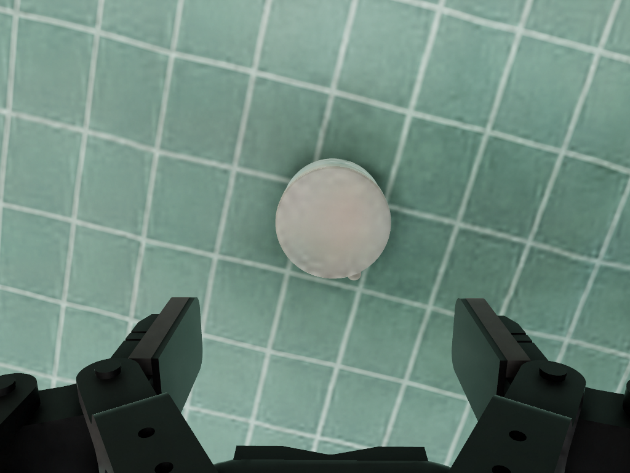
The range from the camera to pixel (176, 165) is 267 mm.
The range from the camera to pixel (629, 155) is 260 mm.
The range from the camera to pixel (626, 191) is 264 mm.
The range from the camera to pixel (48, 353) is 297 mm.
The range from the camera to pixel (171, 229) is 276 mm.
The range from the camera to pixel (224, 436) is 309 mm.
